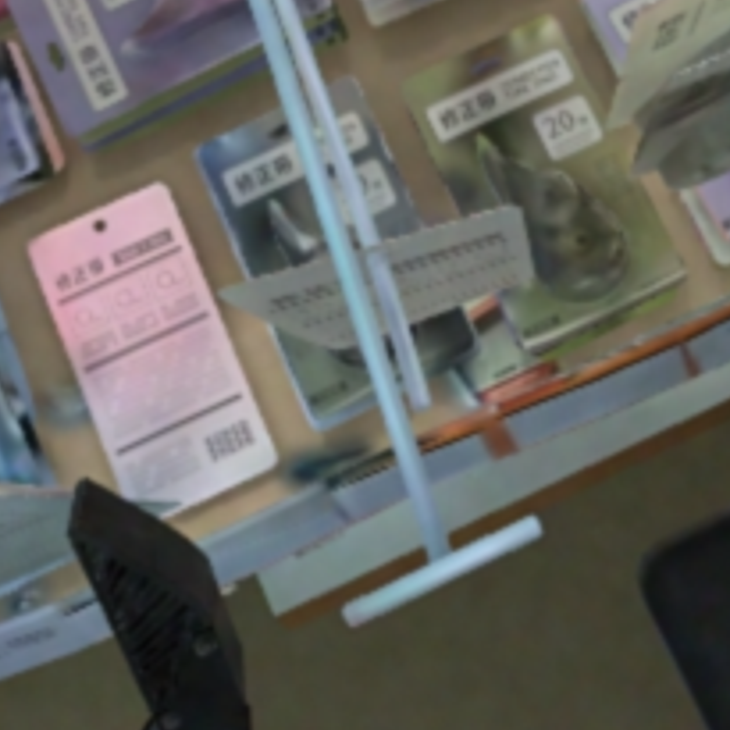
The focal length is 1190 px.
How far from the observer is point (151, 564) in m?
0.33

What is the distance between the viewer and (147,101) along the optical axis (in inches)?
24.27

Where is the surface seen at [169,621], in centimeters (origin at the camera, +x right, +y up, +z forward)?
(-5.2, -6.8, 34.3)

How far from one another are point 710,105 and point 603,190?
0.22m

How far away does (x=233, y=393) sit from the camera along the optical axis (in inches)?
24.52

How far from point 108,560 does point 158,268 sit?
12.66 inches

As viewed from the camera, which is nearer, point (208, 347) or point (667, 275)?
point (667, 275)

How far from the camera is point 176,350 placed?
62.8 cm

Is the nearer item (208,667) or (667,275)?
(208,667)

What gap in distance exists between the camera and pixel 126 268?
2.082ft

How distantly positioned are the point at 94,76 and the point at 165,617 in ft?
1.15

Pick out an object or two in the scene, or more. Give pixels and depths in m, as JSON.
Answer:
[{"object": "green pack", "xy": [553, 176], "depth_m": 0.554}]

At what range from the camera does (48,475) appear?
0.64 metres

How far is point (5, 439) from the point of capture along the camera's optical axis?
623 millimetres

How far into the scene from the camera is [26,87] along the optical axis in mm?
649

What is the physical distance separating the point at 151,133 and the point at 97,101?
0.05 meters

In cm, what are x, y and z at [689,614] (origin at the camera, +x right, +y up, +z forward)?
(33.5, -25.3, 124.3)
